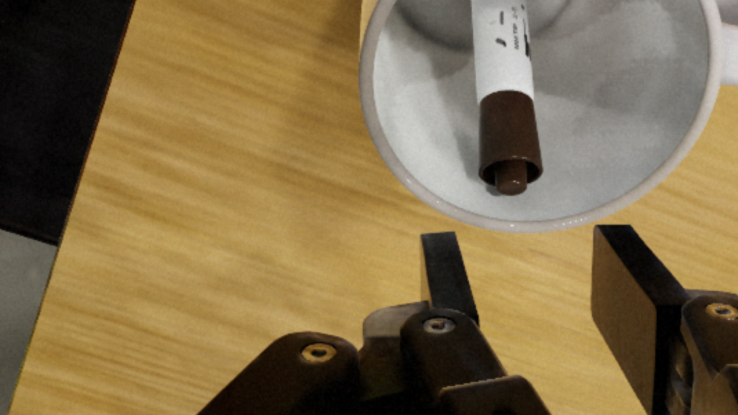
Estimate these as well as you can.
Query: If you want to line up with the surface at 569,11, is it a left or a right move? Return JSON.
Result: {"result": "right"}
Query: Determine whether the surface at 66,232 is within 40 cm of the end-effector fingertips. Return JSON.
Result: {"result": true}
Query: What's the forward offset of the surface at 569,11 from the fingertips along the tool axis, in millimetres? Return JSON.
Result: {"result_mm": 152}
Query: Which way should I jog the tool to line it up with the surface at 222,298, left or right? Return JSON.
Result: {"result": "left"}
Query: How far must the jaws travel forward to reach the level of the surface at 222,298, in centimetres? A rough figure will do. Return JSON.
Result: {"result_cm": 20}
